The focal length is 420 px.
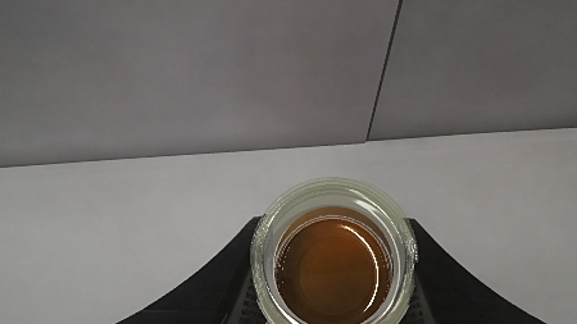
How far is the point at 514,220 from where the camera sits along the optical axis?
1.002ft

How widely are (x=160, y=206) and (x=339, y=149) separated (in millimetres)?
147

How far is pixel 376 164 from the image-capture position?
1.091 feet

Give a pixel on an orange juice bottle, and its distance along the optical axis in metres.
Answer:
(339, 250), 0.130 metres

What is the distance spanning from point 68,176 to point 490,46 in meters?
0.326

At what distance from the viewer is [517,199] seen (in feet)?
1.020

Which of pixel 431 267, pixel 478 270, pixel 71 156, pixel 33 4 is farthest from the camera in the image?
pixel 71 156

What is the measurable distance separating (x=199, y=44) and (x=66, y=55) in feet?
0.226

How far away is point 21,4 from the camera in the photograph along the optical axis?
0.618 ft

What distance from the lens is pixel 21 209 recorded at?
1.140 ft

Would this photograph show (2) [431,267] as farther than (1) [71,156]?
No

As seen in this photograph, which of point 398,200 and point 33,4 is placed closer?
point 33,4

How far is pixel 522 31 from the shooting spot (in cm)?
20.9

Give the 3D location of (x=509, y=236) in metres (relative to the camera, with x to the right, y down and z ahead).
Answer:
(0.167, 0.056, 0.302)

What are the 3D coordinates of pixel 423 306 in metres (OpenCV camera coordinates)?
(0.027, 0.028, 0.080)

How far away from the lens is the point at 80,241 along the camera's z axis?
0.333 m

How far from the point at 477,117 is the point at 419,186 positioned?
69 mm

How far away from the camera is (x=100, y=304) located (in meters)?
0.315
